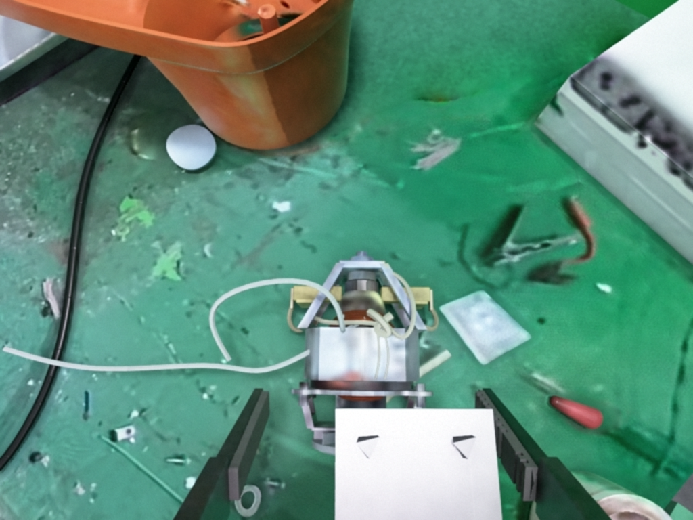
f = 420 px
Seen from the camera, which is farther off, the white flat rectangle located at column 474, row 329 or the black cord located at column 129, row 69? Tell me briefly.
The more distant is the black cord.
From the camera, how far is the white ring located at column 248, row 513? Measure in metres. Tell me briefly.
About 0.274 m.
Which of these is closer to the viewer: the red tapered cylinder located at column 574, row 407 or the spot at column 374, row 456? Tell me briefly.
That's the spot at column 374, row 456.
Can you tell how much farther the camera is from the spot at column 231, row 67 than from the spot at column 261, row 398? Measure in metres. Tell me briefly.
Roughly 0.035 m farther from the camera.
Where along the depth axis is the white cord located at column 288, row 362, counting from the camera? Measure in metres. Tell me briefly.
It's about 0.253 m away.
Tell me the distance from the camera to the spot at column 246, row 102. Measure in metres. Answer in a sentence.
The camera is 0.267 m from the spot at column 246, row 102.
